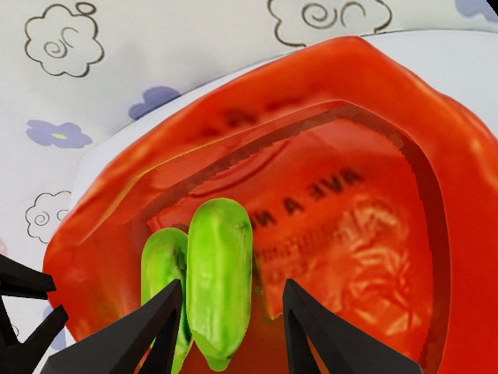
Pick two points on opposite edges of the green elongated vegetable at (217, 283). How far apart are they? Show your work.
Actual size ≈ 4.1 cm
Endpoints: (186, 283), (251, 285)
Size in pixels = √((251 - 186)² + (285 - 283)²) = 65 px
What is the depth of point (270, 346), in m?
0.15
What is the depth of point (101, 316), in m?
0.12
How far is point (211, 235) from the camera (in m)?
0.14
